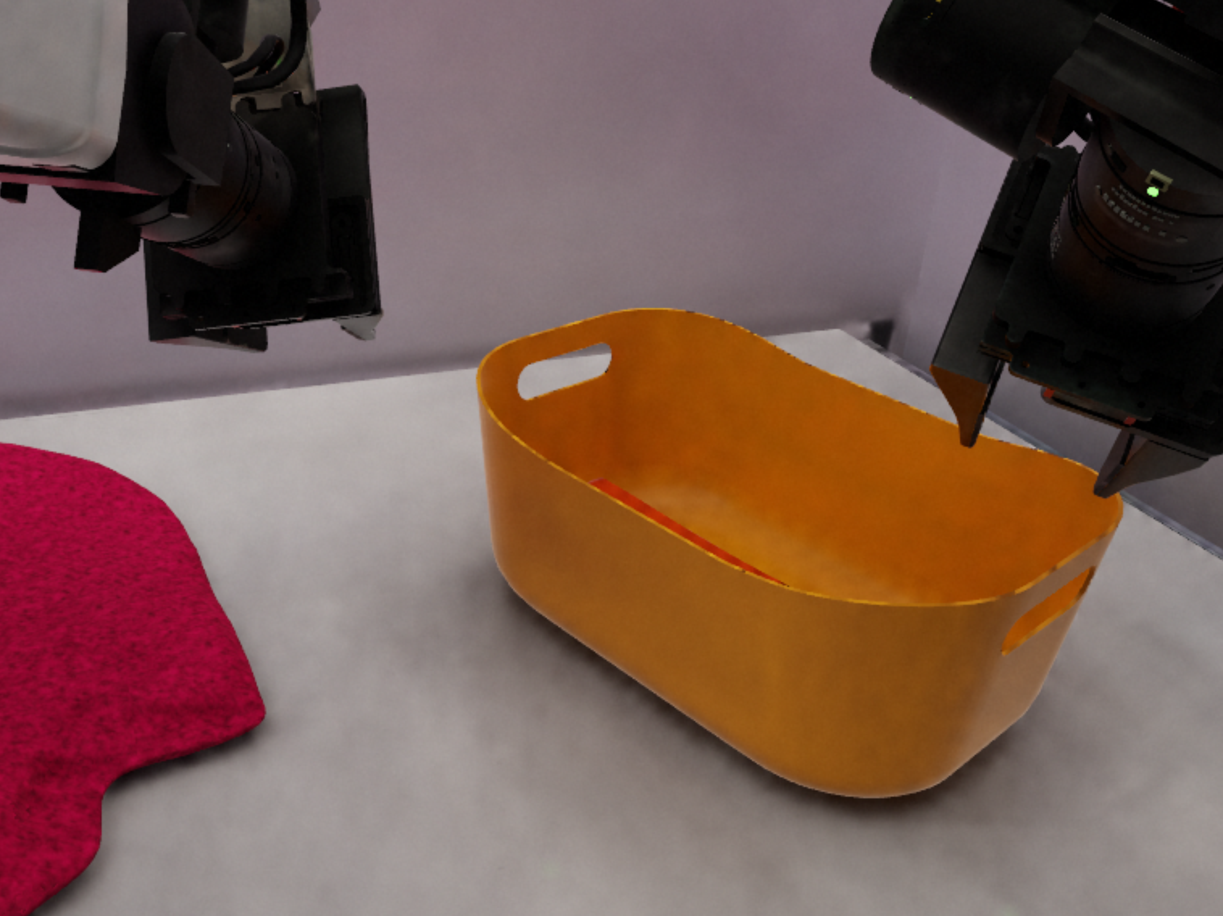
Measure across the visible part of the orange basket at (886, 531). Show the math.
Actual span ≈ 28.4 cm
Opposite edges: (482, 440), (1050, 668)
Span in the image = √((1050 - 482)² + (668 - 440)²) = 612 px
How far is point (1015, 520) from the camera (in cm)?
64.9
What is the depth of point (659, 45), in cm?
93.6
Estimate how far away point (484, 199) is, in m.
0.931
